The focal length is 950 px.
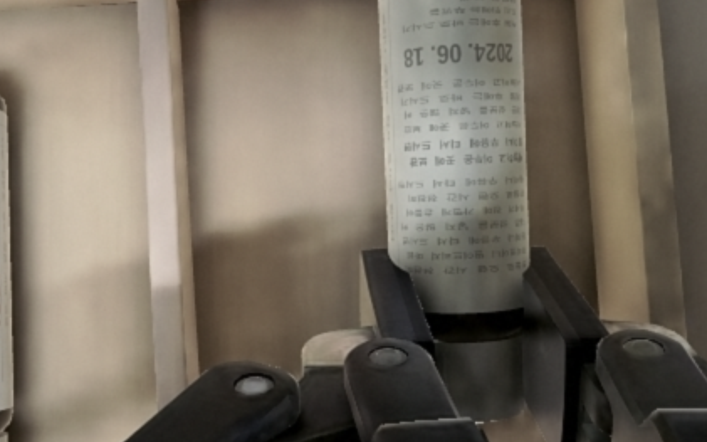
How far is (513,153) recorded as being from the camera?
158 millimetres

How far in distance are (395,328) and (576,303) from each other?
0.030 meters

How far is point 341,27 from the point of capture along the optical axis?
0.635ft

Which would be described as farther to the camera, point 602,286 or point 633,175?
point 602,286

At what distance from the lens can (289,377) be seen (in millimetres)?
123

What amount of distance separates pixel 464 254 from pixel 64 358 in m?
0.084

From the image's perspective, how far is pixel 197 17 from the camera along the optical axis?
0.192 metres

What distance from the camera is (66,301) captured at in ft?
0.609

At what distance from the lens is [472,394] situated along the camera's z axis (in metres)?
0.158

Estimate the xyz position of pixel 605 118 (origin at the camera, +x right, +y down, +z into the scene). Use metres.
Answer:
(0.047, -0.019, 0.184)

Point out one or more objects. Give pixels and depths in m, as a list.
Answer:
- small bottle (429, 135): 0.155 m

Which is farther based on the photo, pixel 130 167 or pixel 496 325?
pixel 130 167

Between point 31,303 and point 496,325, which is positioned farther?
point 31,303

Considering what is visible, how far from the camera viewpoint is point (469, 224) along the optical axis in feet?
0.508

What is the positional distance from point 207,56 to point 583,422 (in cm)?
10.2

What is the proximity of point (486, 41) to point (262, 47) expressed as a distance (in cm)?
5.5

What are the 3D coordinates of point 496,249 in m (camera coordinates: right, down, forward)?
(0.023, 0.005, 0.156)

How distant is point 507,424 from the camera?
19.1 centimetres
